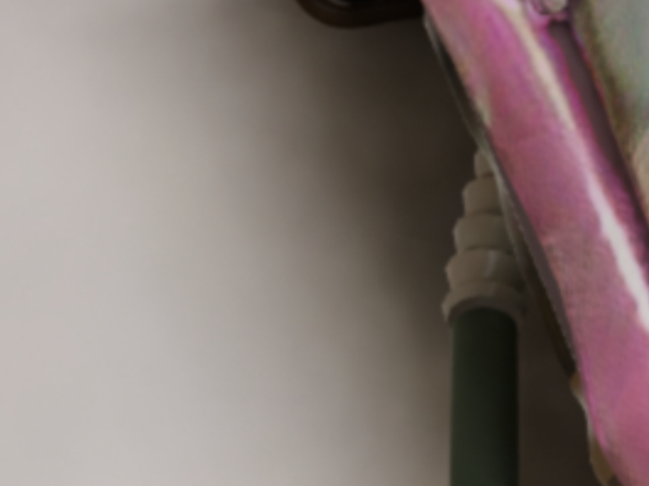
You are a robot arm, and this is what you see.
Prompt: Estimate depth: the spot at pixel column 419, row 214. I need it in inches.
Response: Estimated at 41.8 inches.

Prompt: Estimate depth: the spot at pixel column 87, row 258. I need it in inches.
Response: Estimated at 39.7 inches.

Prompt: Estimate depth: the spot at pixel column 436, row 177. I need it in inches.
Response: Estimated at 42.3 inches.

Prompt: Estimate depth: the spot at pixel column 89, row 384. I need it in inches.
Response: Estimated at 38.4 inches.

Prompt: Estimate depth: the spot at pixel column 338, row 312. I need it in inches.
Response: Estimated at 40.3 inches.

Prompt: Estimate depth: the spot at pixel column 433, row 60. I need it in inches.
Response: Estimated at 43.8 inches.

